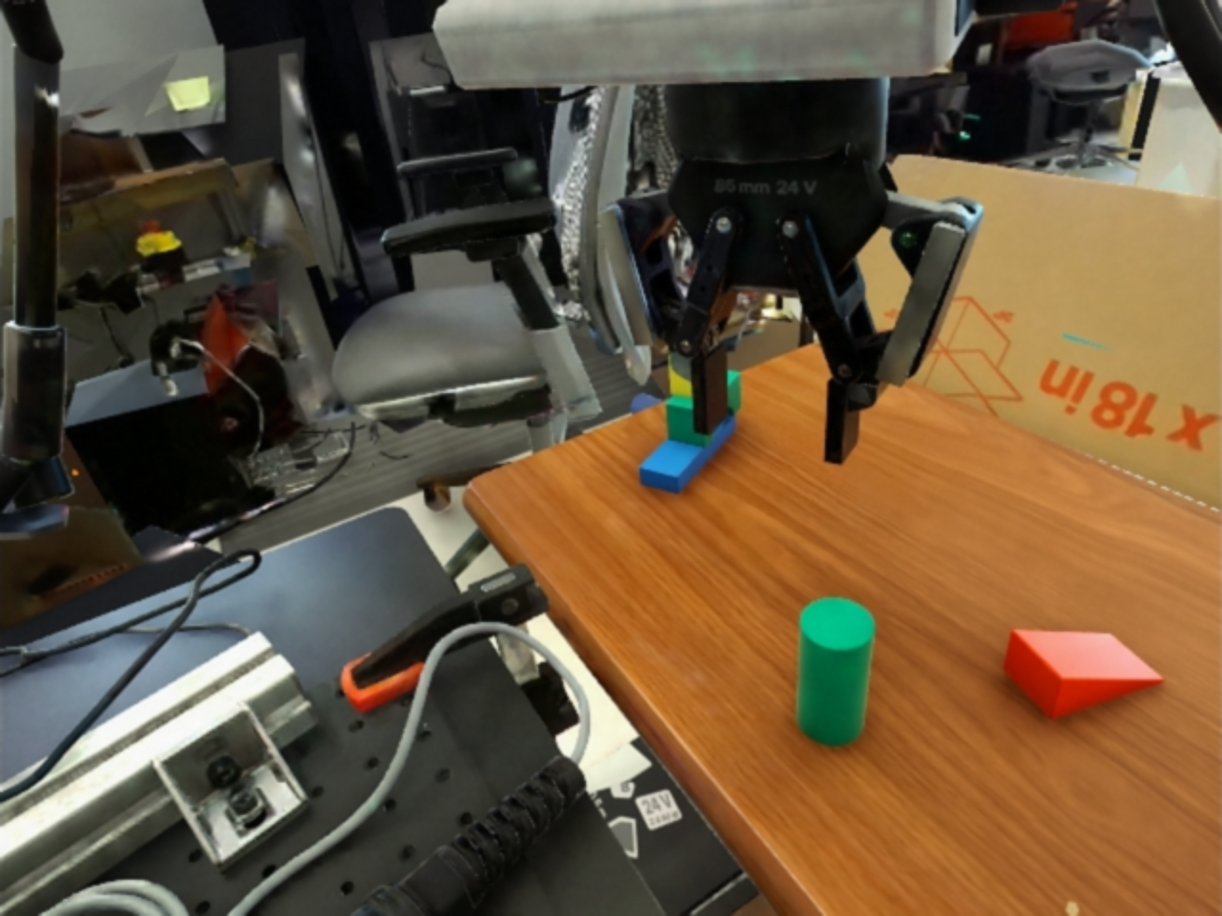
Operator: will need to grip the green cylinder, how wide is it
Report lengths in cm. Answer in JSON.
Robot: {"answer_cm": 2.9}
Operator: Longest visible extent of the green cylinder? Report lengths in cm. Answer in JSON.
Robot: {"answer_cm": 6.7}
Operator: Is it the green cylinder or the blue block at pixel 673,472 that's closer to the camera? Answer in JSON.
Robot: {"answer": "green cylinder"}
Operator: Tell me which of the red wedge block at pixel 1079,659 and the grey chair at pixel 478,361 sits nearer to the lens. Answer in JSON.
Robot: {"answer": "red wedge block"}
